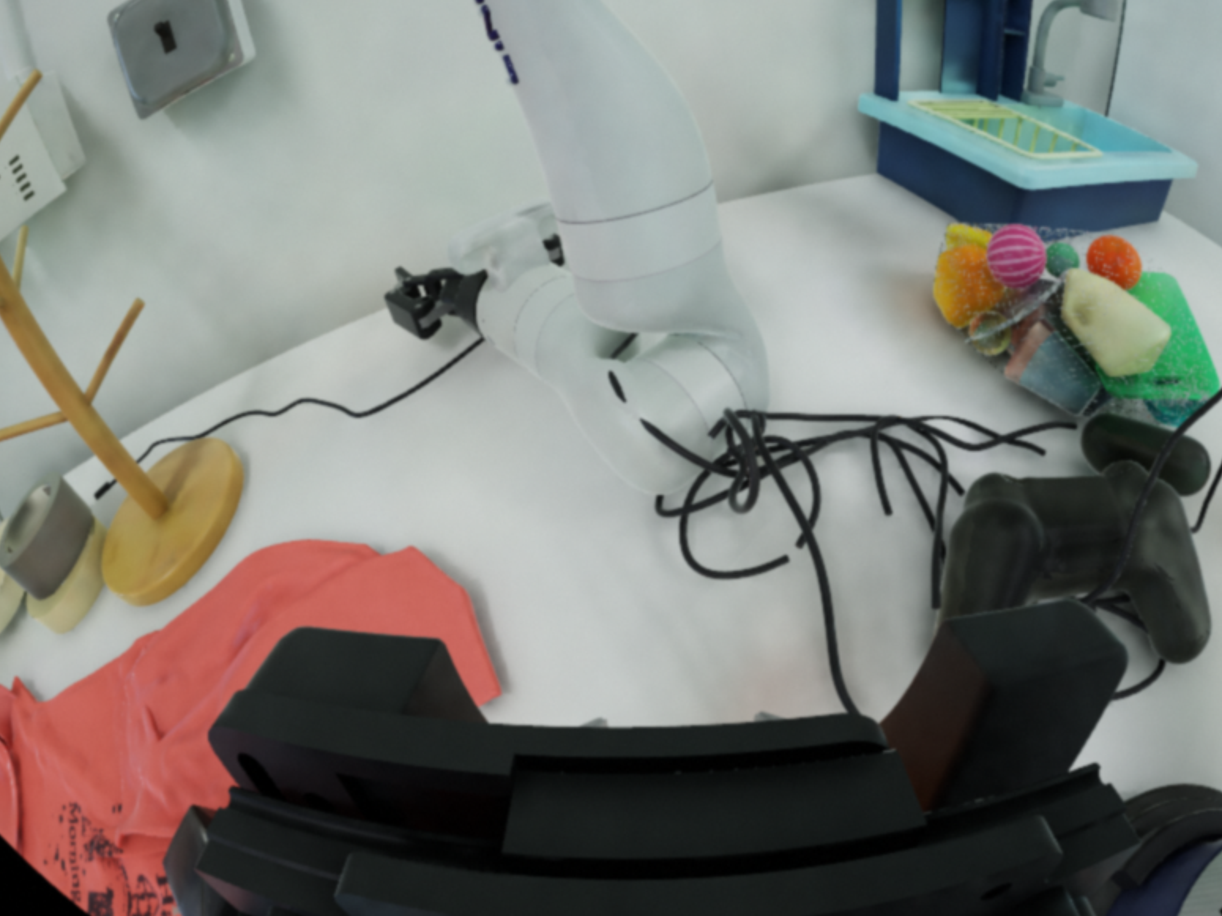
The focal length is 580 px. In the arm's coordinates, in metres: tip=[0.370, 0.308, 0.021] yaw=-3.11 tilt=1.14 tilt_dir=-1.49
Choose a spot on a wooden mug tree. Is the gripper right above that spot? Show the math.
Wooden mug tree: pixel (141, 566)
Spot straight below the gripper: (699, 779)
Error right in the picture ≈ -0.403 m
Error up in the picture ≈ 0.103 m
Picture right, in the arm's axes = (cos(yaw), sin(yaw)) = (cos(-3.11), sin(-3.11)) = (-1.000, -0.032)
Picture up, in the arm's axes = (-sin(yaw), cos(yaw)) = (0.032, -1.000)
Move = error right × picture right + error up × picture up = -0.403 × (-1.000, -0.032) + 0.103 × (0.032, -1.000) = (0.406, -0.090) m
Goal = tip + move = (0.370, 0.308) + (0.406, -0.090) = (0.776, 0.218) m
Length of the move = √(0.406² + (-0.090)²) = 0.416 m
Lined up (within 0.02 m)? 0.416 ≥ 0.02, so no
